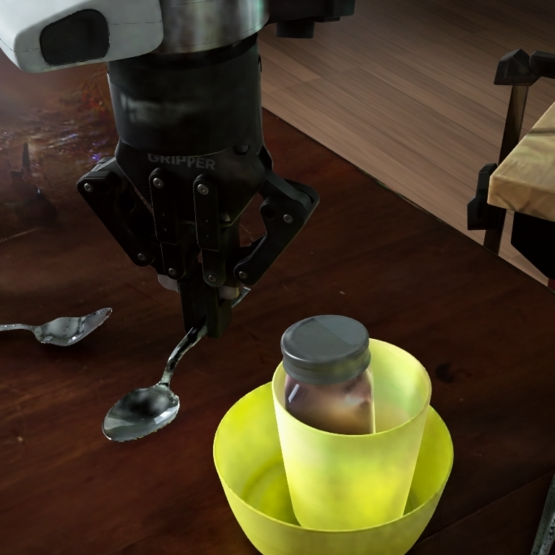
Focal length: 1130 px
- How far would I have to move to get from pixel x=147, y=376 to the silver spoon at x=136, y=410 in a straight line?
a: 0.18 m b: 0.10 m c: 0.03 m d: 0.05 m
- b
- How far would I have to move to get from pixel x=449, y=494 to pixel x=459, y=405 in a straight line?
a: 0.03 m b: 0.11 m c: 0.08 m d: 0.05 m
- c
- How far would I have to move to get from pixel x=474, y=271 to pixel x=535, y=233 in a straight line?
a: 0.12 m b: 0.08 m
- a
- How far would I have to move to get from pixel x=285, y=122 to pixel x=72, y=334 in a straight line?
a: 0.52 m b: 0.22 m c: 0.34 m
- c
